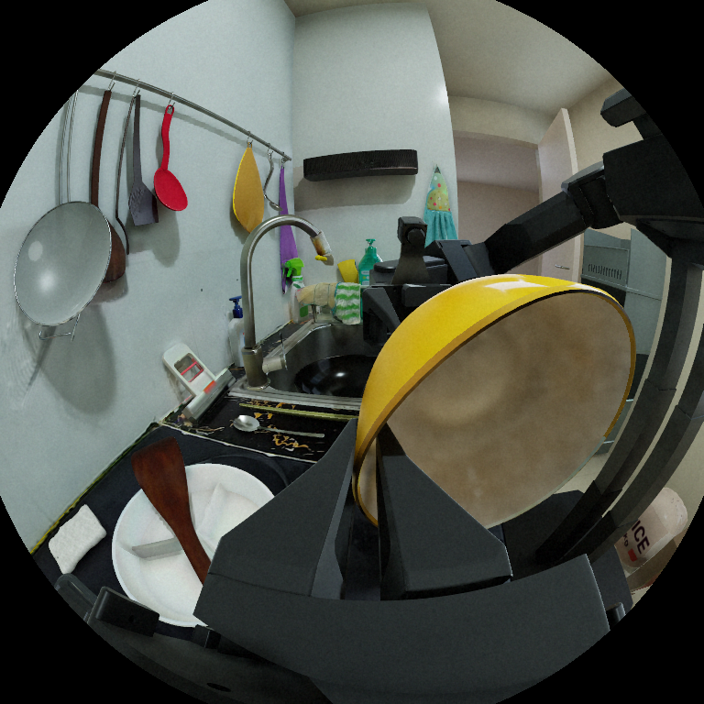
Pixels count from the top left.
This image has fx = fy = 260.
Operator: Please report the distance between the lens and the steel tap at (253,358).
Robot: About 48.3 centimeters from the camera.
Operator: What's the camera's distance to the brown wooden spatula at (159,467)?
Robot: Looks like 23.5 centimeters.
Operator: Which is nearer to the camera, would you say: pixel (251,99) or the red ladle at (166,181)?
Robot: the red ladle at (166,181)
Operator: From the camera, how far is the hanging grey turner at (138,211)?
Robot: 27.6 centimeters from the camera.
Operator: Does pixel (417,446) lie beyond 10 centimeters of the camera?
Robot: Yes.
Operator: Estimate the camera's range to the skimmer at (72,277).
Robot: Maybe 18.8 centimeters.
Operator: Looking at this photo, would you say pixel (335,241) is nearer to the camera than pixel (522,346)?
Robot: No.
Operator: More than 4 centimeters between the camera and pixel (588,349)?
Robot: Yes.
